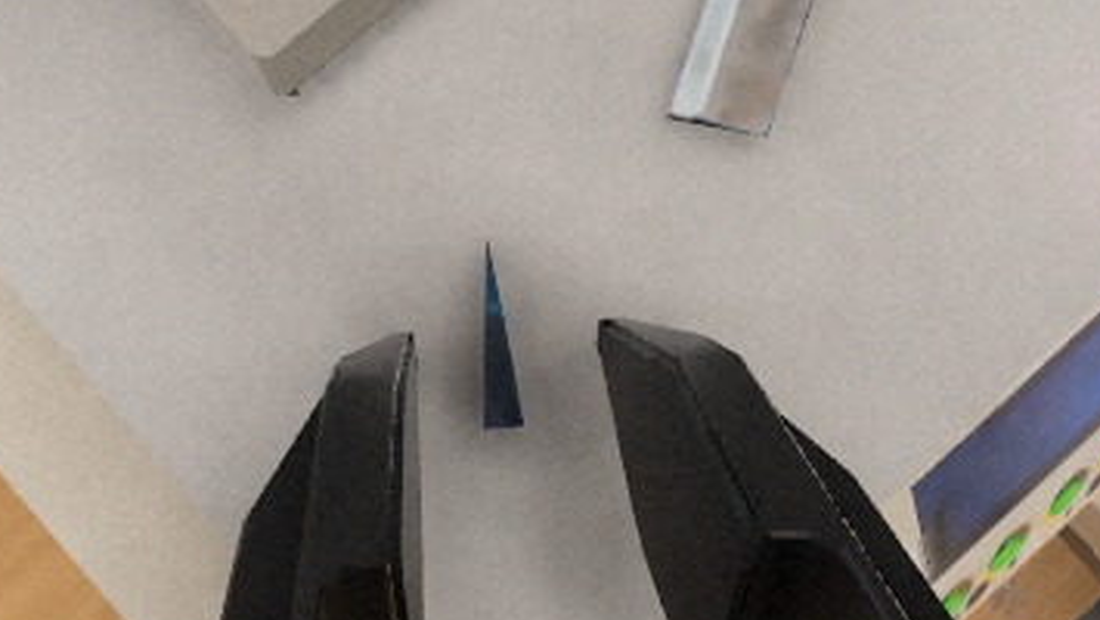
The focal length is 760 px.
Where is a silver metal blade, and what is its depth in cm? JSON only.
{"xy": [732, 72], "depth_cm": 13.5}
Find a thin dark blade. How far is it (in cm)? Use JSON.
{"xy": [497, 382], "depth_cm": 12.8}
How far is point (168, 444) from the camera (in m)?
0.132
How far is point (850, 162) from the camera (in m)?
0.137
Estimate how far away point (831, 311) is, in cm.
13.6
